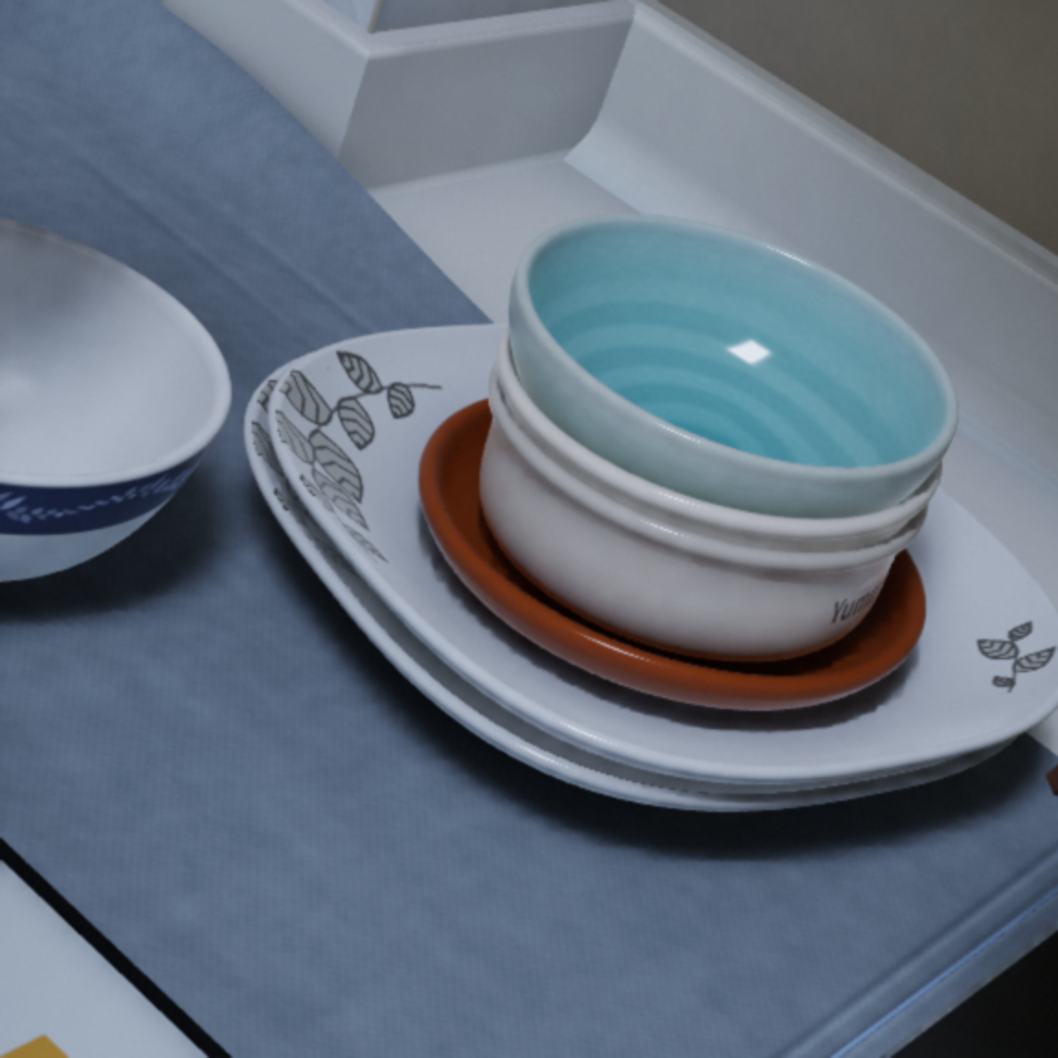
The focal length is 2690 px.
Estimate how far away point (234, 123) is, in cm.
88.2
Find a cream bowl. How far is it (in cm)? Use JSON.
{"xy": [687, 517], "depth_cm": 64.3}
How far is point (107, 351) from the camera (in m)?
0.688
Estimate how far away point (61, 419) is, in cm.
68.7
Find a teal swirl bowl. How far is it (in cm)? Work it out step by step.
Location: (792, 421)
Endpoints: (508, 295), (950, 442)
Apparent size = √((950 − 508)² + (442 − 295)²) = 466 px
Actual size ≈ 11.6 cm
Depth = focal length × actual size / apparent size = 2690 × 11.6 / 466 = 67.0 cm
